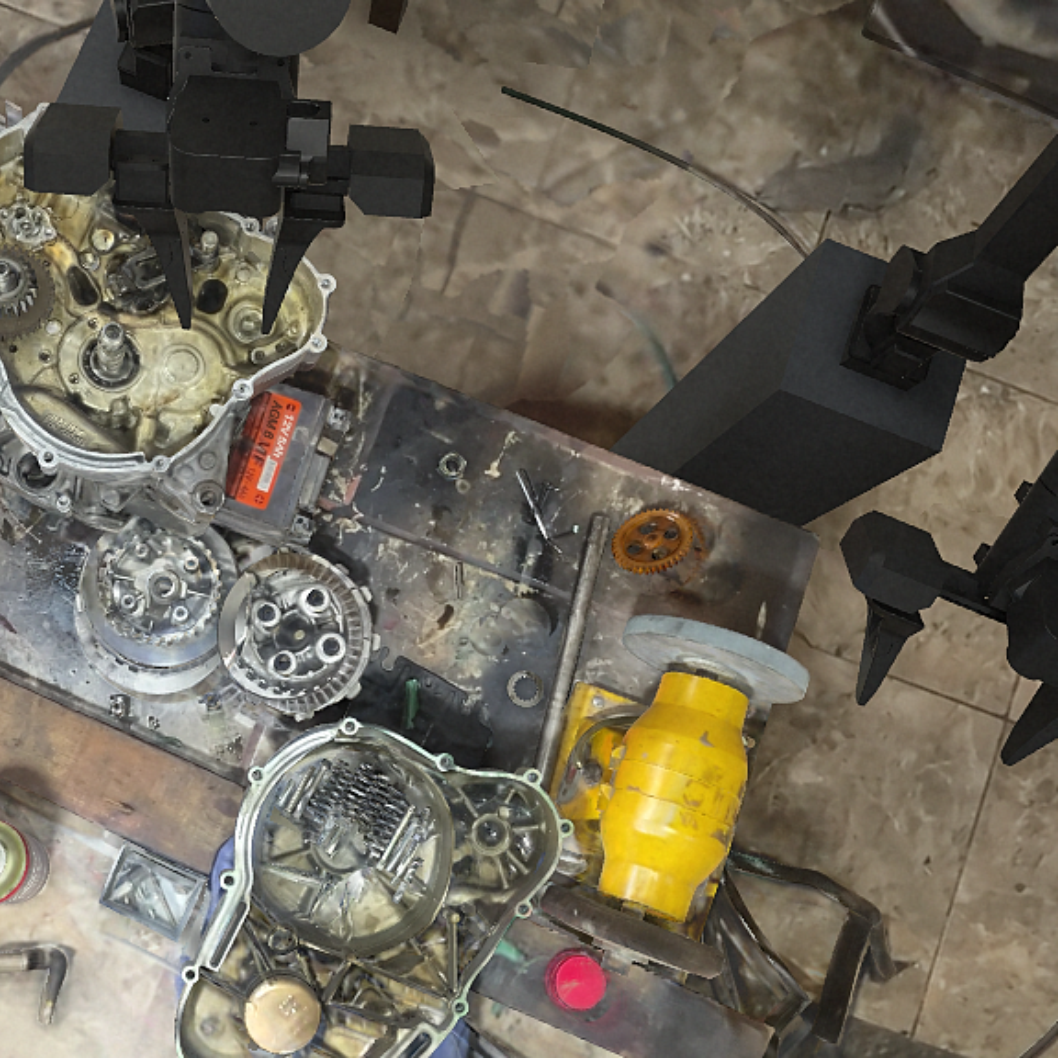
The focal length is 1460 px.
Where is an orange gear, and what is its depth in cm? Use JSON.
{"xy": [656, 537], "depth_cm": 110.4}
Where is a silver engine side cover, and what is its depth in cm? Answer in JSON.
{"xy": [281, 946], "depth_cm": 96.1}
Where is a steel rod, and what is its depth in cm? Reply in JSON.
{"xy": [561, 678], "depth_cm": 109.0}
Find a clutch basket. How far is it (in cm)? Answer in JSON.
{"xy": [315, 638], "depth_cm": 105.9}
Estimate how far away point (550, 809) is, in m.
0.969
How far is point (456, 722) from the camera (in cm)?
108.2
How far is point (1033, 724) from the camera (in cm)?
81.5
